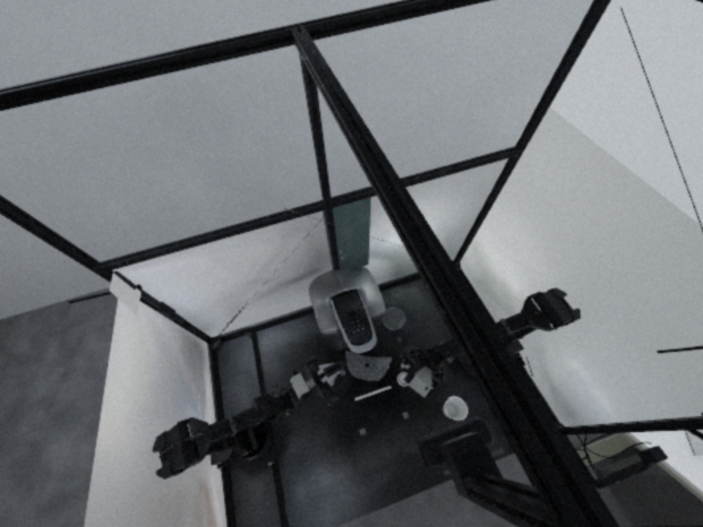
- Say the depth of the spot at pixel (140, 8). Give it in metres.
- Depth: 1.11 m.
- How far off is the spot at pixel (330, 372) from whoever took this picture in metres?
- 0.94 m, roughly.
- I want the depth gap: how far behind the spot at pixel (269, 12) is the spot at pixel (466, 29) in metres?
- 0.37 m.
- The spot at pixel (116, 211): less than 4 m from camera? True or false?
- True.
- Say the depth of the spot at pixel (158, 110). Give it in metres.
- About 1.40 m from the camera.
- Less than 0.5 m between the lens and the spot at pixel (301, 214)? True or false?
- False.
